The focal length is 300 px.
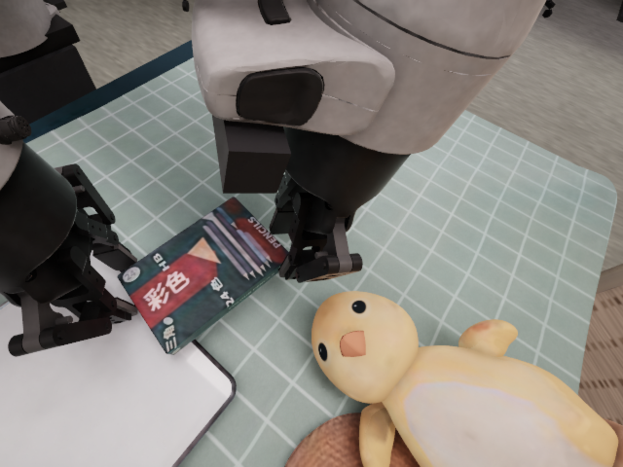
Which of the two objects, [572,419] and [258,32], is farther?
[572,419]

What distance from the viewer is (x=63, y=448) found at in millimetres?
223

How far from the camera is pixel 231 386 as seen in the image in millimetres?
266

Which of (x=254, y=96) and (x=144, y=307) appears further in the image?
(x=144, y=307)

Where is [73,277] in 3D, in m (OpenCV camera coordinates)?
(-0.156, 0.029, 0.185)

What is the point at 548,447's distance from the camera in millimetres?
215

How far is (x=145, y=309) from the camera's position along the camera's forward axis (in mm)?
254

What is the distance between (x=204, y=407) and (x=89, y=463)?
0.092 meters

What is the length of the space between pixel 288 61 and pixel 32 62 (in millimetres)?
583

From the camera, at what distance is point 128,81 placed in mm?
448

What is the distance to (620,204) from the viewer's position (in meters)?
1.575

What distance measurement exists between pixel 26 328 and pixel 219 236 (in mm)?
157

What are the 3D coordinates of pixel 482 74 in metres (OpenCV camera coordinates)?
(0.062, -0.059, 0.118)

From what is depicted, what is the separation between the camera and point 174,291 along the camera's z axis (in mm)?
263

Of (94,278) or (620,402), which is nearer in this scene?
(94,278)

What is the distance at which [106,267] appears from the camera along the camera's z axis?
0.298 m
